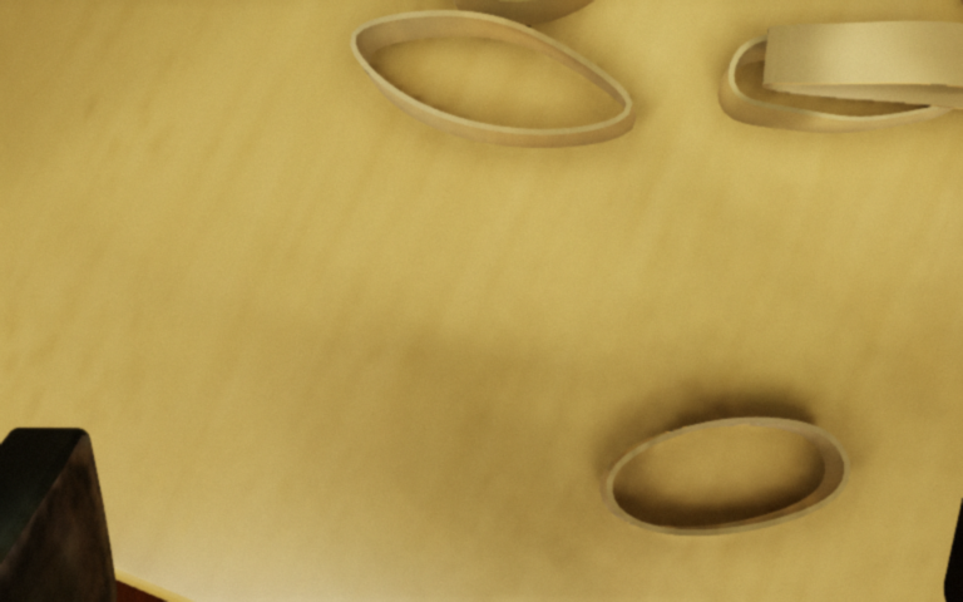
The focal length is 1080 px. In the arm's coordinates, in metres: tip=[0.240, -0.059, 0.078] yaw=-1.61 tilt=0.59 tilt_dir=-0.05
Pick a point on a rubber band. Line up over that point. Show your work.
Rubber band: at (750, 107)
Going straight down, the gripper lands at: (498, 456)
Offset right in the picture ≈ 0.057 m
Offset up in the picture ≈ 0.077 m
Picture right, in the arm's axes = (cos(yaw), sin(yaw)) = (cos(-1.61), sin(-1.61)) = (-0.039, -0.999)
Picture up, in the arm's axes = (-sin(yaw), cos(yaw)) = (0.999, -0.039)
Move = offset right × picture right + offset up × picture up = 0.057 × (-0.039, -0.999) + 0.077 × (0.999, -0.039) = (0.075, -0.060) m
Target = tip + move = (0.240, -0.059) + (0.075, -0.060) = (0.315, -0.119) m
Length of the move = √(0.075² + (-0.060)²) = 0.096 m
Lined up already (within 0.02 m)? 0.096 ≥ 0.02, so no
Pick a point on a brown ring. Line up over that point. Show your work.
Brown ring: at (840, 474)
Going straight down, the gripper lands at: (498, 456)
Offset right in the picture ≈ 0.073 m
Offset up in the picture ≈ -0.004 m
Picture right, in the arm's axes = (cos(yaw), sin(yaw)) = (cos(-1.61), sin(-1.61)) = (-0.039, -0.999)
Picture up, in the arm's axes = (-sin(yaw), cos(yaw)) = (0.999, -0.039)
Move = offset right × picture right + offset up × picture up = 0.073 × (-0.039, -0.999) + (-0.004) × (0.999, -0.039) = (-0.007, -0.073) m
Target = tip + move = (0.240, -0.059) + (-0.007, -0.073) = (0.233, -0.132) m
Length of the move = √((-0.007)² + (-0.073)²) = 0.073 m
Lined up already (within 0.02 m)? 0.073 ≥ 0.02, so no
